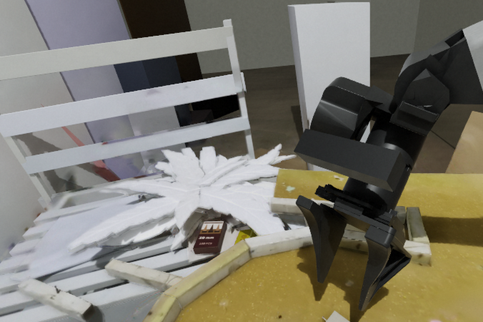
The true width of the small maroon box located at (213, 233) is 0.062 m.
The depth of the wooden stick located at (138, 276) is 0.593 m.
